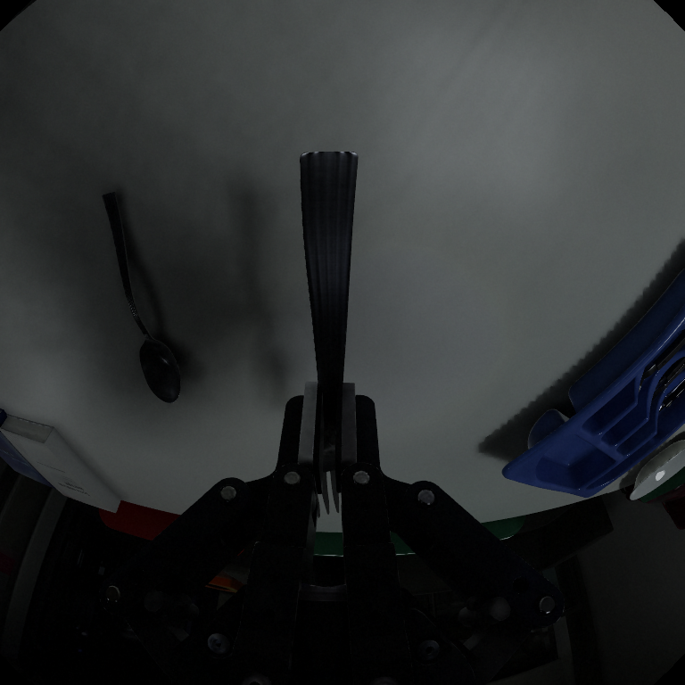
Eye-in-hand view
> Along the approach direction, how far is the blue cutlery rack @ 604,408 past the fingertips, in centimeters?
7.3
> Figure out the distance from the fingertips to the utensil @ 681,339. (in centimeters)
40.2
